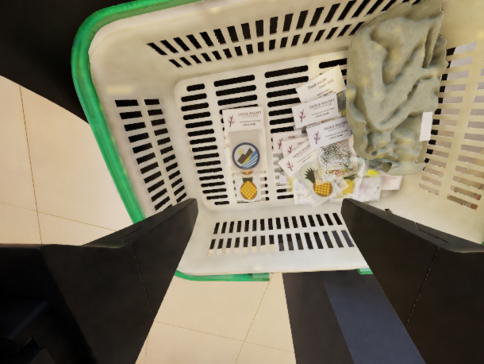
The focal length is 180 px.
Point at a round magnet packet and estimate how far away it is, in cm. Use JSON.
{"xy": [246, 154], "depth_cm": 28.4}
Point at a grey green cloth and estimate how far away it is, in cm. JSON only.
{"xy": [390, 75], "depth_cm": 20.5}
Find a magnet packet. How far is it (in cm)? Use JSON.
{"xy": [353, 194], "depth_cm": 29.6}
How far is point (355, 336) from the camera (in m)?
0.222
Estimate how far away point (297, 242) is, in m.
0.416
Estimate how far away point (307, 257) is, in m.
0.236
